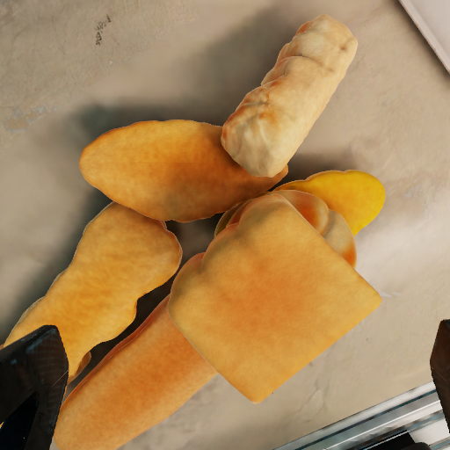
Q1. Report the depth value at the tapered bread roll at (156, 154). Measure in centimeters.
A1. around 25.4 cm

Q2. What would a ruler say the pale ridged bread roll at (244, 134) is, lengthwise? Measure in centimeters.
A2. around 10.4 cm

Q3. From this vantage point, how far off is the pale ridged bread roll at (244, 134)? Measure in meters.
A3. around 0.224 m

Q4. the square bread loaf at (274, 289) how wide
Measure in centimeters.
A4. around 8.4 cm

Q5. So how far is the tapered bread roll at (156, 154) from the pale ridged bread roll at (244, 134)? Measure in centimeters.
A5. around 6.3 cm

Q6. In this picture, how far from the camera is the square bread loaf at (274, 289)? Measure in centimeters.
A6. around 19.0 cm

